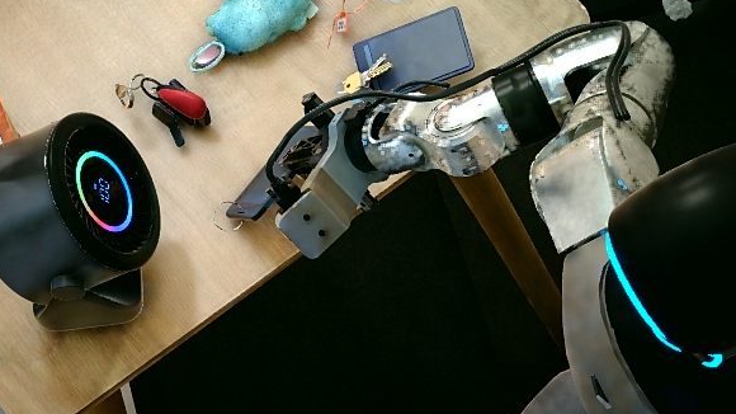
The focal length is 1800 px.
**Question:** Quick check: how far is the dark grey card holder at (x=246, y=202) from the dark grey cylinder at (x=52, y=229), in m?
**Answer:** 0.21 m

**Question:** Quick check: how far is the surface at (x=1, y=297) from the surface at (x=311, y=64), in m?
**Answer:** 0.37 m

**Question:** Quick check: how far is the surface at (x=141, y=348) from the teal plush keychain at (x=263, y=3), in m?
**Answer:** 0.36 m

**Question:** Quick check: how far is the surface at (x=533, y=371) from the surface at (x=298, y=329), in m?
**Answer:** 0.32 m

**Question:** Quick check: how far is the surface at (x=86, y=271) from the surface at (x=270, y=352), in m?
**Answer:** 0.92 m

